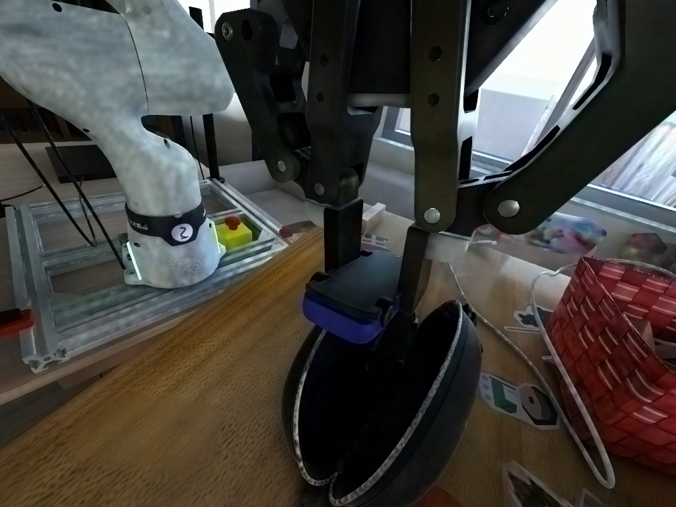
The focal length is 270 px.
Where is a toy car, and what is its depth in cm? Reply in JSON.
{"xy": [368, 297], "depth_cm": 9.5}
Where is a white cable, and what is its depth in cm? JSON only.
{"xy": [584, 413], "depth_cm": 15.1}
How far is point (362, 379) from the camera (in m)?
0.202
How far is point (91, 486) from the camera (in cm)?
13.7
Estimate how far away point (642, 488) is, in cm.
17.5
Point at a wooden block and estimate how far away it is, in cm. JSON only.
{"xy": [377, 208], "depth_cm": 41.0}
